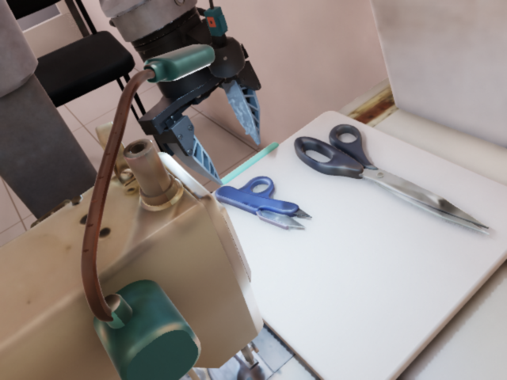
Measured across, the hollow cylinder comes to 0.016 m.
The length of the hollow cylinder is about 0.030 m.
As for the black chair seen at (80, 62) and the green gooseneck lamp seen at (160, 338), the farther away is the black chair.
